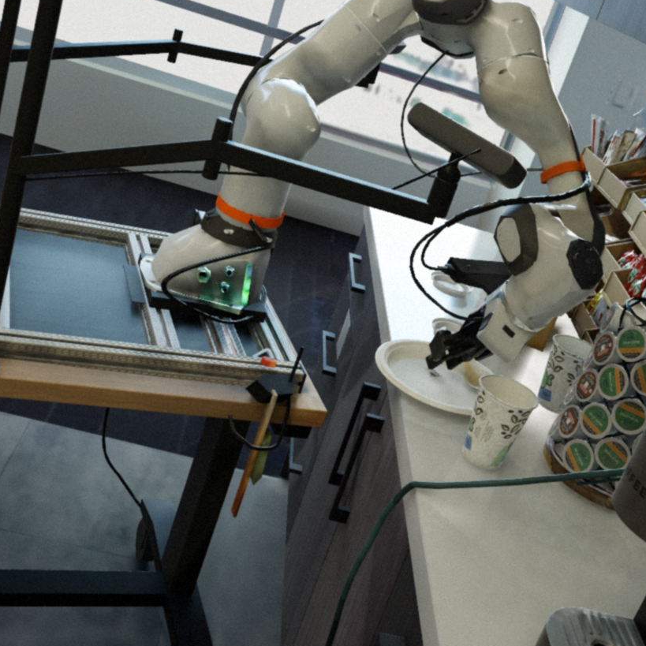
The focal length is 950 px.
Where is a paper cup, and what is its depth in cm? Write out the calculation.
Location: (485, 436)
Opposite edges: (466, 459), (515, 380)
Apparent size = sqrt((515 - 466)^2 + (459 - 380)^2) = 93 px
True size ≈ 13.3 cm
Depth = focal length * true size / apparent size = 950 * 13.3 / 93 = 135.9 cm
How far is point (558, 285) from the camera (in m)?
1.318
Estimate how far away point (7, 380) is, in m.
1.294
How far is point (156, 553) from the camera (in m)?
1.999
